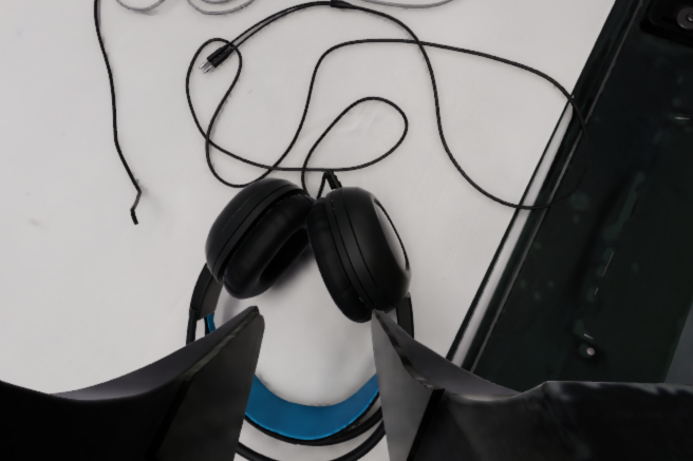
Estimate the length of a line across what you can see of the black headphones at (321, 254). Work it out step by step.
Physical span ≈ 15.1 cm
Opposite edges: (206, 258), (406, 252)
Span in the image = √((406 − 206)² + (258 − 252)²) = 200 px
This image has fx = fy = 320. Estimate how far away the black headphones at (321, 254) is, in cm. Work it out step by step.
Depth = focal length × physical span ÷ span in the image = 320 × 15.1 ÷ 200 = 24.2 cm
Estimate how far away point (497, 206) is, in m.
0.303
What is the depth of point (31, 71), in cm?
39.2
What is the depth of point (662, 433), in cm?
3.2
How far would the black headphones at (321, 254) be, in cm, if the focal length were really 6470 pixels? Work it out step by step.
Depth = focal length × physical span ÷ span in the image = 6470 × 15.1 ÷ 200 = 488.5 cm
